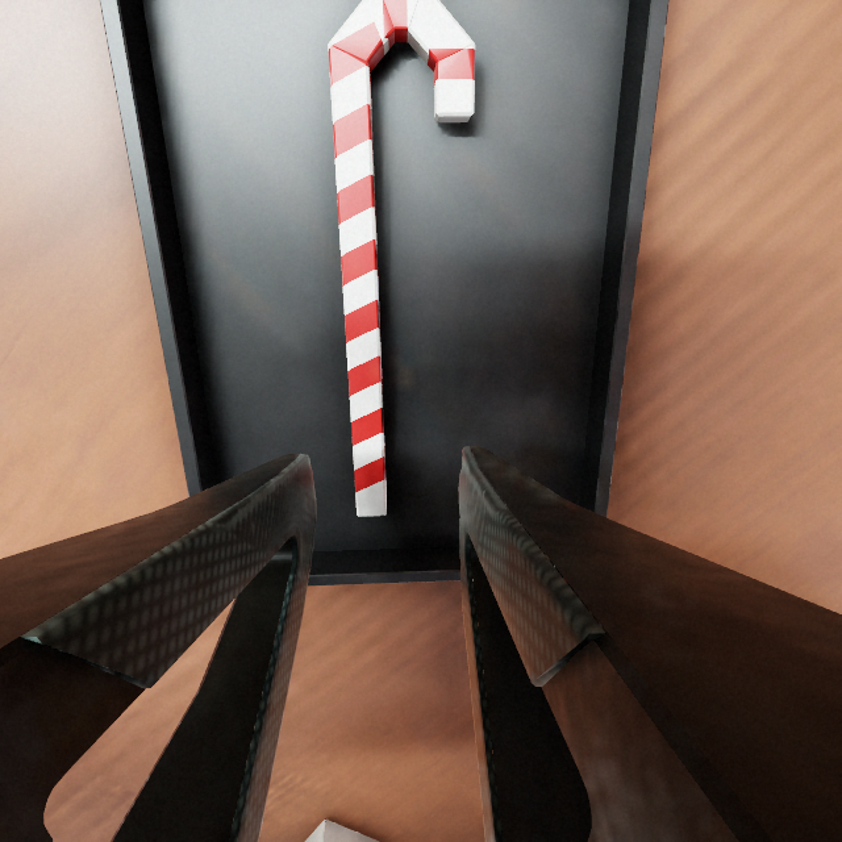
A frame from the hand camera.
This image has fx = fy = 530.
How far does the arm still need to advance before the fingertips are even with the candy cane at [408, 16], in centimeters? Format: JSON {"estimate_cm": 3.3}
How far does the arm still need to advance before the fingertips are even with point [337, 513], in centimeters? Format: JSON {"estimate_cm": 2.5}
How far does the arm still need to advance before the fingertips are even with point [159, 271], in centimeters? Format: JSON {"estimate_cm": 2.3}
How far does the arm still need to advance before the fingertips are even with point [217, 282], in centimeters? Format: JSON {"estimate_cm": 3.2}
Operator question: how far should I jog the arm left/right and up/down to center on the candy cane at [408, 16], in centimeters? Format: JSON Count left and down as positive. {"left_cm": -0.4, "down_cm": -6.9}
image from the wrist: is it up or down to get on point [217, 282]
Format: JSON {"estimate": "up"}
Self-check: in my camera frame, up or down to aim at point [337, 513]? Format: JSON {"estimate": "down"}
Quick one: is point [337, 513] leftward of the tool tip? Format: JSON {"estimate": true}
